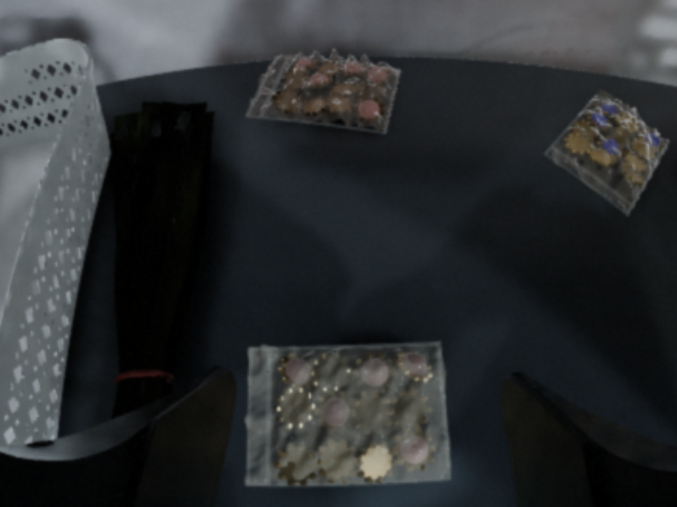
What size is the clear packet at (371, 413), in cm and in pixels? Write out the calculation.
True span ~ 8.2 cm
Edges: (244, 417), (446, 412)
Span in the image = sqrt((446 - 244)**2 + (417 - 412)**2) = 202 px
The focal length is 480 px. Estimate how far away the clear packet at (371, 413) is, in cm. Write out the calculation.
Depth = focal length * true span / span in the image = 480 * 8.2 / 202 = 19.5 cm
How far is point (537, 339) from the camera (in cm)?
20.8
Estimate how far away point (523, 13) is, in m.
0.26
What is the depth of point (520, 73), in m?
0.28
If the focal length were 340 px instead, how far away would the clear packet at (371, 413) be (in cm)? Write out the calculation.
Depth = focal length * true span / span in the image = 340 * 8.2 / 202 = 13.8 cm
